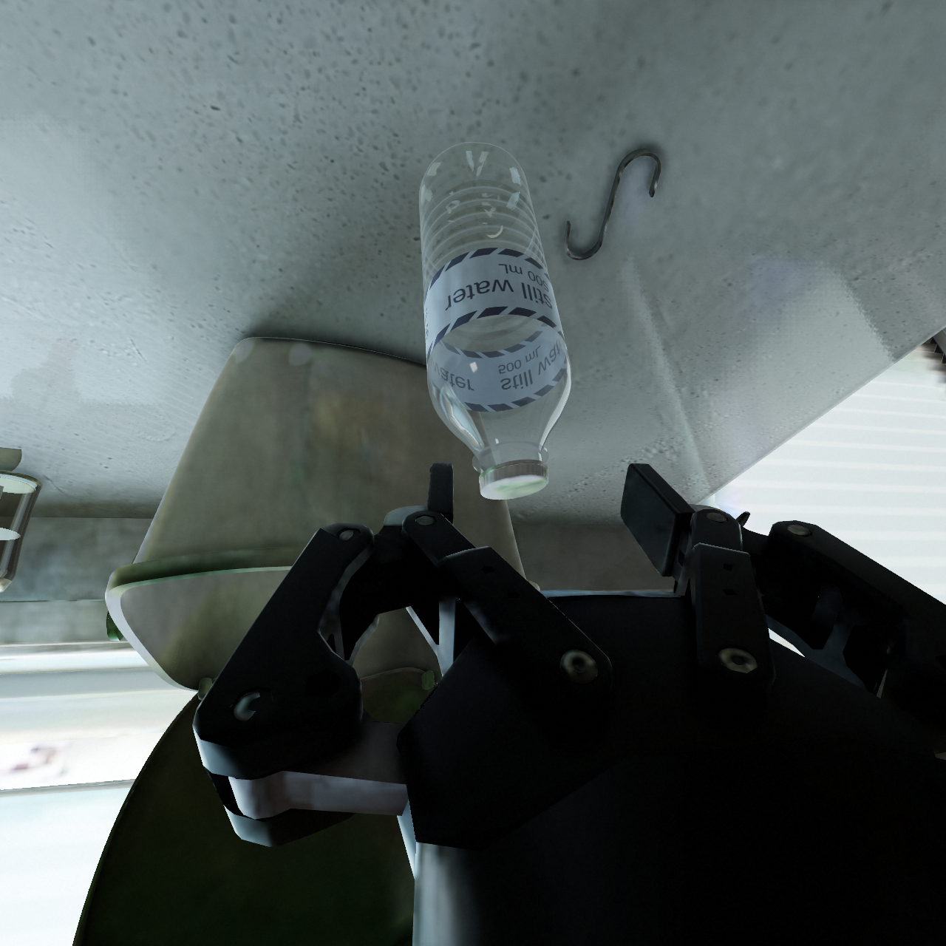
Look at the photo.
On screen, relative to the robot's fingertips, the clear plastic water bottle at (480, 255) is higher.
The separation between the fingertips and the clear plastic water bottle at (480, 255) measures 10.1 cm.
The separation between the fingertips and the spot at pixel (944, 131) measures 32.5 cm.
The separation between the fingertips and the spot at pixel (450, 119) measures 20.2 cm.
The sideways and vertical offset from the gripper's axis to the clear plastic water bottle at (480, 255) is 1.5 cm left and 7.3 cm up.
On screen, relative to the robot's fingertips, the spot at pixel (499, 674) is lower.
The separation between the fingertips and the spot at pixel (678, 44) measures 22.4 cm.
